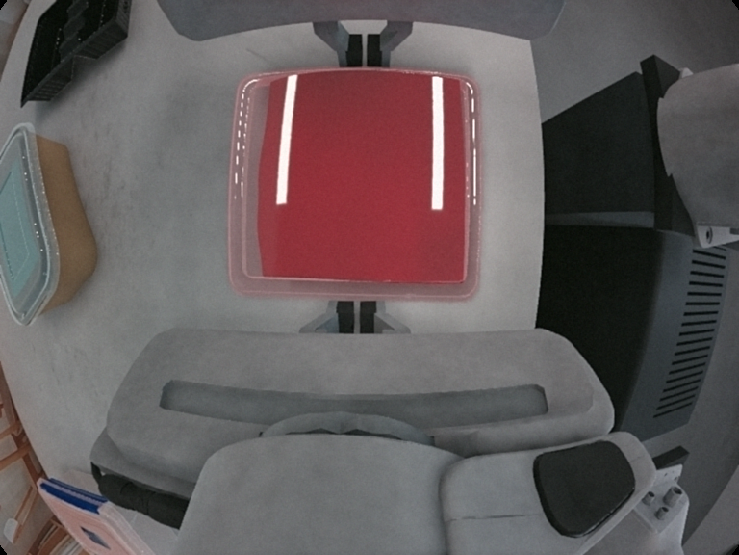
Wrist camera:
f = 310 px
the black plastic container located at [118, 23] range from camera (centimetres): 14.7
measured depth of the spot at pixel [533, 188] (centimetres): 19.5
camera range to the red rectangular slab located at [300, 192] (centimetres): 17.0
